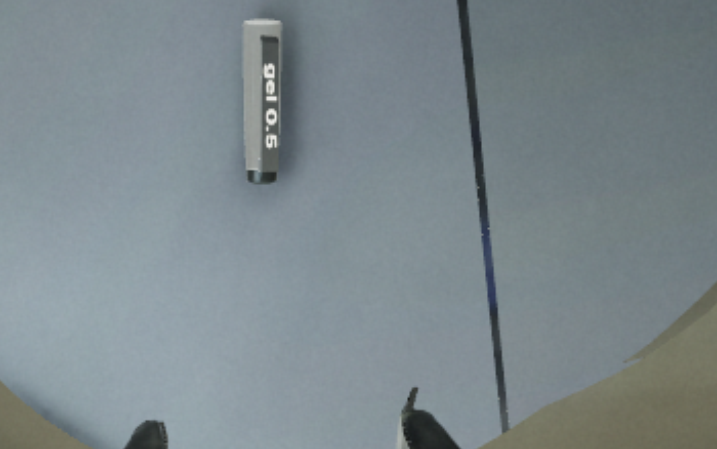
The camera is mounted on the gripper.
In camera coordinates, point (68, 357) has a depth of 24.5 cm.
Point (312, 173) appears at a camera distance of 24.8 cm.
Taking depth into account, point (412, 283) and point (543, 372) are 5.3 cm apart.
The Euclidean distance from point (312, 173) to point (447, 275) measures 5.5 cm.
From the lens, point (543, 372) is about 26.3 cm away.
